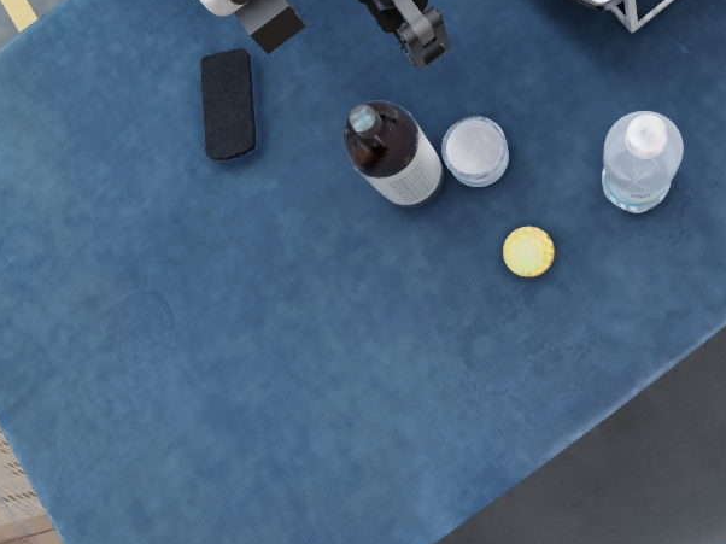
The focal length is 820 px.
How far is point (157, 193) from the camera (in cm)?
86.4
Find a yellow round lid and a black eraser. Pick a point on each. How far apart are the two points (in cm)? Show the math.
Yellow round lid: at (532, 247), depth ≈ 77.7 cm
Black eraser: at (223, 116), depth ≈ 83.9 cm
Difference in the image plane ≈ 33.5 cm
Depth difference = 83.9 - 77.7 = 6.2 cm
Straight-line distance = √(difference in the image plane² + depth difference²) = √(33.5² + 6.2²) = 34.1 cm
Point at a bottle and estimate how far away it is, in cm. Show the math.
Position in the image: (403, 165)
Opposite edges: (367, 180), (420, 127)
Apparent span = √((420 - 367)² + (180 - 127)²) = 75 px
Physical span ≈ 6.5 cm
Distance = focal length · physical span / apparent span = 820 · 6.5 / 75 = 71.1 cm
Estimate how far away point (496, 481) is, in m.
0.756
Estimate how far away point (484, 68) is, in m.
0.823
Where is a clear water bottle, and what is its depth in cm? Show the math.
Position in the image: (639, 183)
Opposite edges: (604, 145), (674, 175)
Apparent span = √((674 - 604)² + (175 - 145)²) = 76 px
Physical span ≈ 6.0 cm
Distance = focal length · physical span / apparent span = 820 · 6.0 / 76 = 64.7 cm
